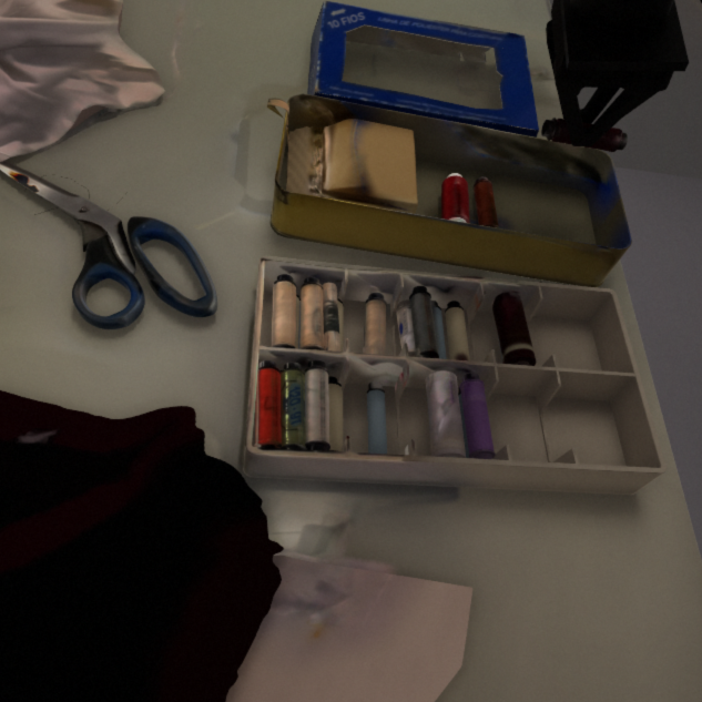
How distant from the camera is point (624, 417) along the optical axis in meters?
0.42

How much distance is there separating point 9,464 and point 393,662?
22.9 cm

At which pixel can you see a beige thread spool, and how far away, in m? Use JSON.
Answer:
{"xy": [372, 341], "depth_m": 0.419}

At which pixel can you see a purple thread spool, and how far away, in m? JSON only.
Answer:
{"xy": [476, 428], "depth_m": 0.387}

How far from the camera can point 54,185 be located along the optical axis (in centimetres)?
46.4

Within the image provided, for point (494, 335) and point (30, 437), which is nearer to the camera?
point (30, 437)

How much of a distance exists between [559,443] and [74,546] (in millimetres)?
292

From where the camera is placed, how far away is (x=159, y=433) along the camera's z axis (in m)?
0.37

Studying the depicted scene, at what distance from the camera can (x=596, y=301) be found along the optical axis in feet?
1.51

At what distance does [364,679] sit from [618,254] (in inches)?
13.04

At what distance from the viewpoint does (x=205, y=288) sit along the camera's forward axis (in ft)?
1.40

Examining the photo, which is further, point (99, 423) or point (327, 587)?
point (99, 423)

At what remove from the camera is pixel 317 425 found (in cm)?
36.8

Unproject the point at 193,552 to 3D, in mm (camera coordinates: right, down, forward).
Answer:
(-81, 104, 336)

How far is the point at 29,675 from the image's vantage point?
0.30 m

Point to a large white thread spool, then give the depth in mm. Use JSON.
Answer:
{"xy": [444, 380], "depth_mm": 399}

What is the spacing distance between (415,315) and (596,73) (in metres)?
0.18

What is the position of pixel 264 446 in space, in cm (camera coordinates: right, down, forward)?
(-4.8, 5.2, 35.8)

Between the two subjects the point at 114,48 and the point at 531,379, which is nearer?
the point at 531,379

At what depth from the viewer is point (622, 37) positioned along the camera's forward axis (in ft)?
1.24
